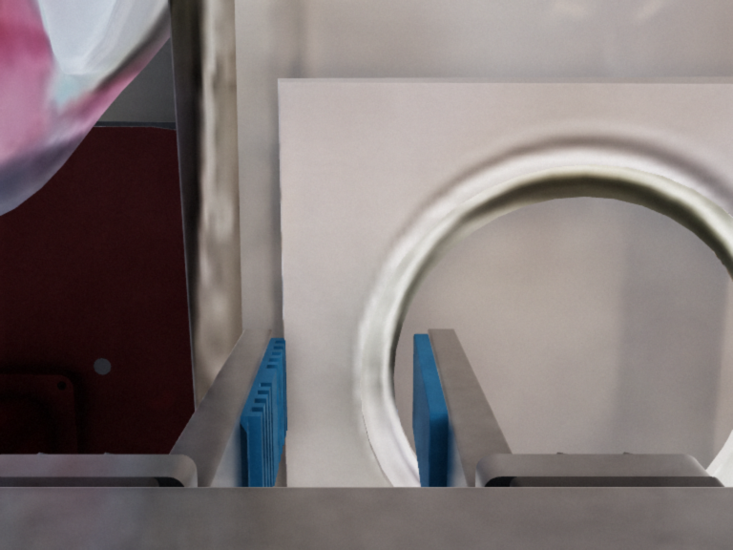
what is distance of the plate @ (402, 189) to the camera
6.7 in
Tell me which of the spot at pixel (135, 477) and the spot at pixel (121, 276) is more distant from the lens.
the spot at pixel (121, 276)
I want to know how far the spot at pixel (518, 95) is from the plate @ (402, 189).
1.1 in
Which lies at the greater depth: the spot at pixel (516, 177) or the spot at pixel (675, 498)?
the spot at pixel (516, 177)
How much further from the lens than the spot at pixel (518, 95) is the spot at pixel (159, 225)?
16.3 in
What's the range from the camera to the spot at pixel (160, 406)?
23.9 in
